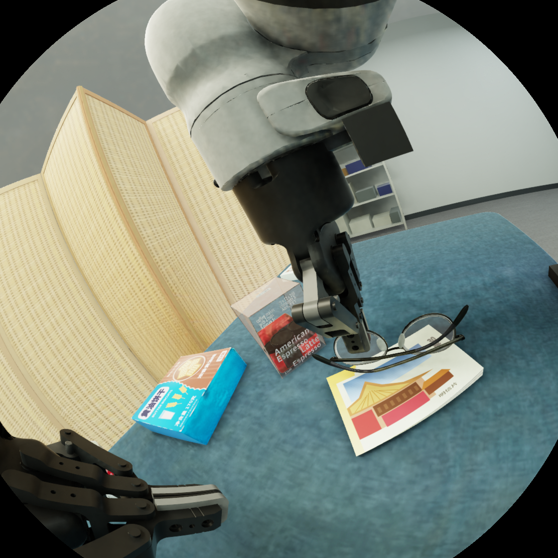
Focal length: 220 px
Which has more distance from the camera: the surface at [64, 153] or the surface at [327, 267]?
The surface at [64, 153].
Which has more distance from the camera: the surface at [142, 148] or the surface at [253, 263]?
The surface at [253, 263].
Which has more distance from the camera: the surface at [109, 201] or the eyeglasses at [443, 335]?
The surface at [109, 201].
How far from the camera would you say the surface at [270, 436] is? (Unit: m)
0.203 m.
Say the depth of the surface at [505, 267]. (Unit: m)
0.232 m.
